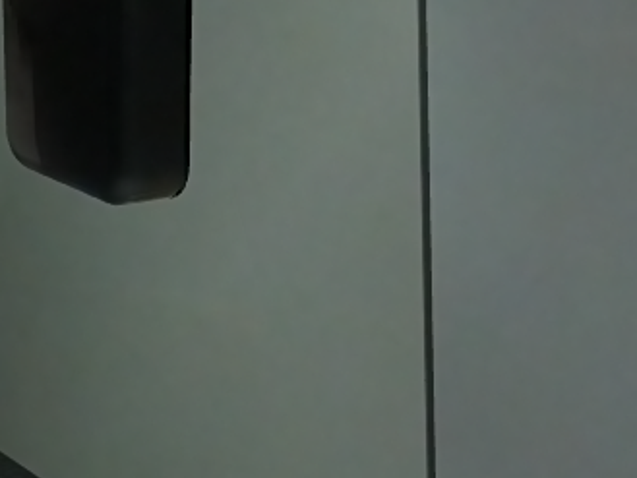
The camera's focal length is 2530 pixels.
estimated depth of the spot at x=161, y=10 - 21 cm
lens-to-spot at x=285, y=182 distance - 206 cm
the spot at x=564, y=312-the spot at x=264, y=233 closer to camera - the spot at x=564, y=312
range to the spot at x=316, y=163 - 201 cm
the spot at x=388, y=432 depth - 199 cm
